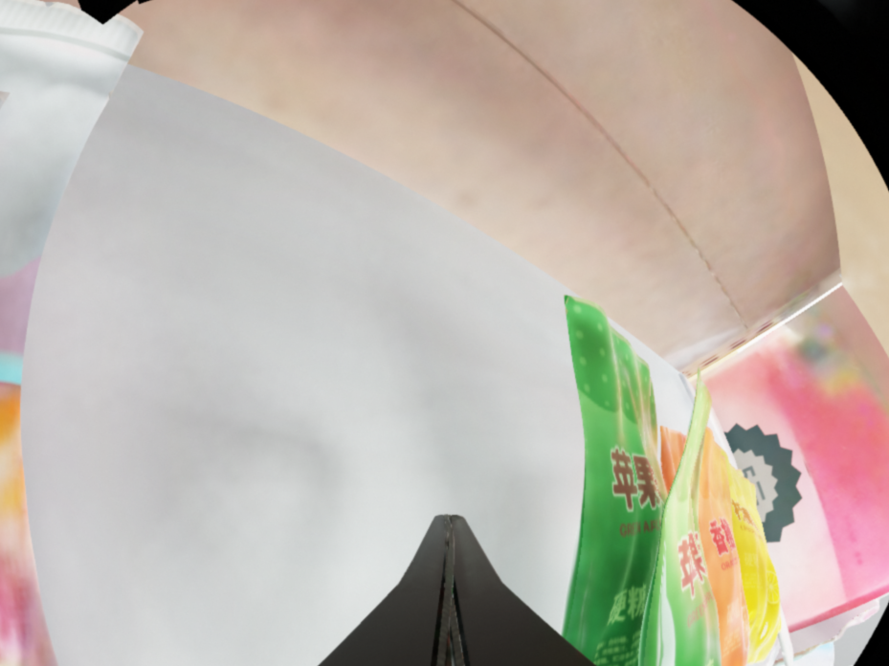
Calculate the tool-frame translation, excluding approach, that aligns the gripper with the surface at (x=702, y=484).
138mm to the right / 56mm down
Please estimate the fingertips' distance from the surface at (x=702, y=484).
~169mm
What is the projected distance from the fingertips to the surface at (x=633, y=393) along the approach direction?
~72mm
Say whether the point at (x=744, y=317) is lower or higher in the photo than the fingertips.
higher
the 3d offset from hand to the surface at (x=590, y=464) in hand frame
44mm to the right / 2mm up / 25mm forward
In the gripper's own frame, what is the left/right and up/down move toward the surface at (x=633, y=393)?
79mm to the right / 3mm up
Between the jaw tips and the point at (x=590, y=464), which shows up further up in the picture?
the point at (x=590, y=464)
